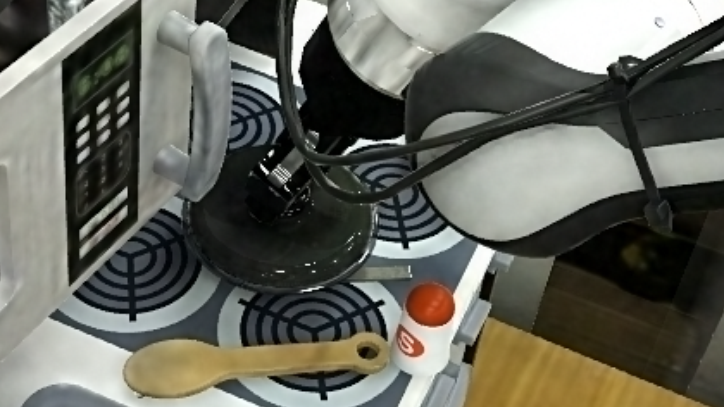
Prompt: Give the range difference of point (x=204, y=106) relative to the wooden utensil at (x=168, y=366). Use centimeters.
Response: -26

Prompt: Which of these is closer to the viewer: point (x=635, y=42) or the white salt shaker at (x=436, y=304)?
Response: point (x=635, y=42)

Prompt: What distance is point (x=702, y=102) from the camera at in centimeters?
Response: 55

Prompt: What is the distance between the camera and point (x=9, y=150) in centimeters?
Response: 56

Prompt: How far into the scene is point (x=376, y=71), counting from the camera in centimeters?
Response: 75

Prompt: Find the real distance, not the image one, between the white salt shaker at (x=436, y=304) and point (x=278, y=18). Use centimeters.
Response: 21

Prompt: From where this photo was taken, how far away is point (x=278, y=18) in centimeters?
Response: 76

